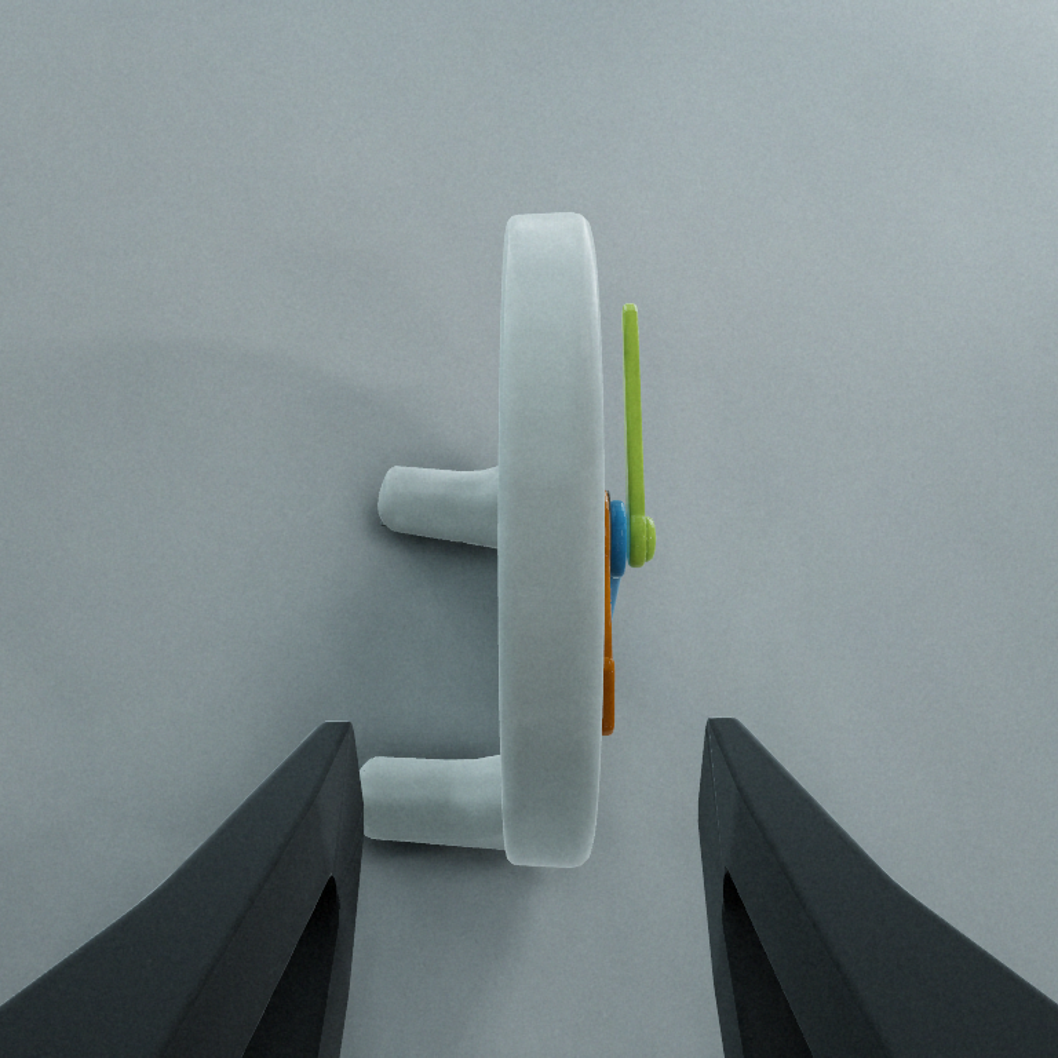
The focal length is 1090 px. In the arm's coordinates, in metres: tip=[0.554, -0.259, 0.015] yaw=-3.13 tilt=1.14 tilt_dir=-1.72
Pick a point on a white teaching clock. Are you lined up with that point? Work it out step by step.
White teaching clock: pixel (543, 364)
Where the gripper would land if lowered vertically: (387, 915)
Gap right in the image ~ -0.003 m
Gap up in the image ~ 0.040 m
Image right, in the arm's axes = (cos(yaw), sin(yaw)) = (cos(-3.13), sin(-3.13)) = (-1.000, -0.012)
Image up, in the arm's axes = (-sin(yaw), cos(yaw)) = (0.012, -1.000)
Move = gap right * image right + gap up * image up = -0.003 * (-1.000, -0.012) + 0.040 * (0.012, -1.000) = (0.003, -0.040) m
Goal = tip + move = (0.554, -0.259) + (0.003, -0.040) = (0.557, -0.299) m
Length of the move = sqrt(0.003**2 + (-0.040)**2) = 0.040 m
Lined up (within 0.02 m)? 0.040 >= 0.02, so no
